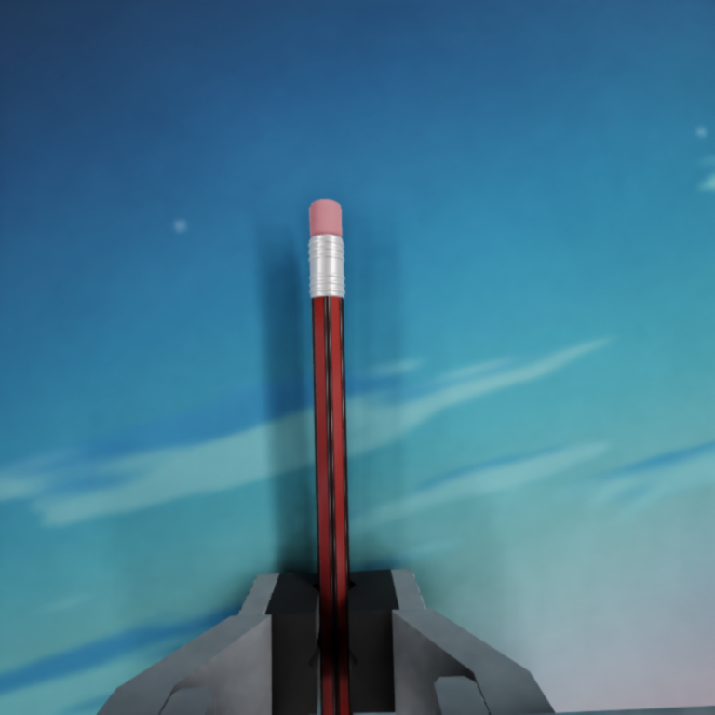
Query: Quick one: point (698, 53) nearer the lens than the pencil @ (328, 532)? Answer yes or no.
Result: no
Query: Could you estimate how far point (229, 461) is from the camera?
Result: 3.3 inches
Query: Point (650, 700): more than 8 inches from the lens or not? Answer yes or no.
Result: no
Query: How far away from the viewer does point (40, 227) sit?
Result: 3.3 inches
